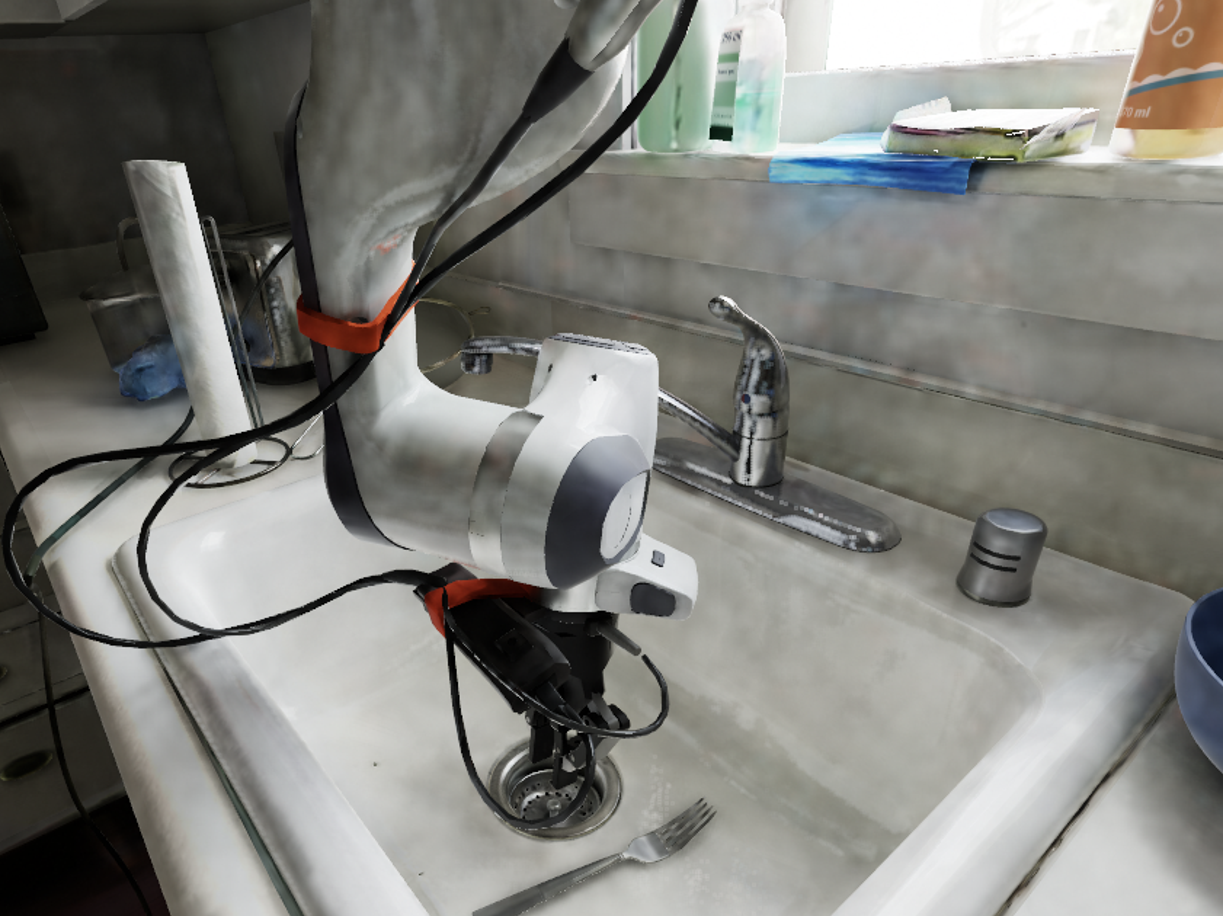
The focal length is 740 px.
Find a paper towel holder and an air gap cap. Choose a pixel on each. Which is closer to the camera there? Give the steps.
Paper towel holder: at (178, 290), depth ~ 68.9 cm
Air gap cap: at (1027, 543), depth ~ 47.5 cm
Compare the depths: 47.5 < 68.9
Closer to the camera: air gap cap
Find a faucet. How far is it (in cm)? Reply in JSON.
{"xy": [790, 495], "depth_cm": 61.8}
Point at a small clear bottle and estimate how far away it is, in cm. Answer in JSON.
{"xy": [759, 92], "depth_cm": 63.0}
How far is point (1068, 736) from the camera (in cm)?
39.0
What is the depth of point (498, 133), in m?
0.24
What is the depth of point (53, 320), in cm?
142.9
